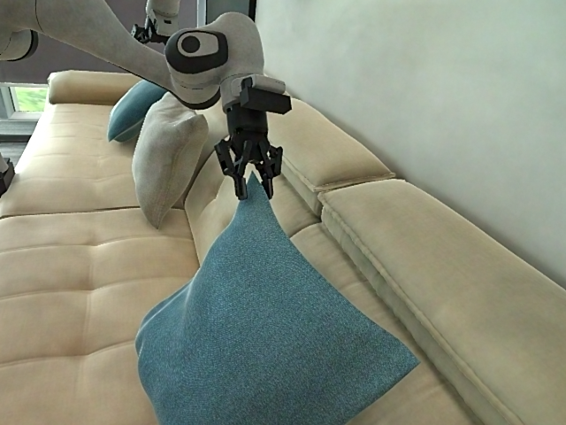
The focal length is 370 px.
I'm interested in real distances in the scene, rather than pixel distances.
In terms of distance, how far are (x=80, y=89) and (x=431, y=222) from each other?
218.1cm

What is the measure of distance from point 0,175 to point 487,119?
57.66 inches

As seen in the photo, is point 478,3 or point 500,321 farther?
point 478,3

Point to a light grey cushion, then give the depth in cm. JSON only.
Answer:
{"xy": [178, 135], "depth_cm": 108.4}

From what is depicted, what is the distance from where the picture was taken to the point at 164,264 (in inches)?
40.47

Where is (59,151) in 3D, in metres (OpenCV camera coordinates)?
(-0.926, -0.251, 1.522)

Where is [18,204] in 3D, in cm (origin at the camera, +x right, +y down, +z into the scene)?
(-87.0, -2.8, 120.6)

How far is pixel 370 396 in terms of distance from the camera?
424mm

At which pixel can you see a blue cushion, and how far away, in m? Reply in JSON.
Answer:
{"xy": [246, 315], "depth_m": 0.482}

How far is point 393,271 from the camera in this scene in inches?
21.57

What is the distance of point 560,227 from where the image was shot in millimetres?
528

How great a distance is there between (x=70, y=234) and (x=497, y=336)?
1109 millimetres

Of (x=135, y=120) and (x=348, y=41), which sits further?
(x=135, y=120)

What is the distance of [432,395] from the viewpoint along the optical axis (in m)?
0.47

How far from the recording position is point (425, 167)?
762 mm

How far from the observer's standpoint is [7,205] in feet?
3.94

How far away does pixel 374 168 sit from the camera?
2.647ft

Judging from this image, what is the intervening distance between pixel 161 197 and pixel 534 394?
1030 millimetres

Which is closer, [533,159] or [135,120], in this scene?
[533,159]
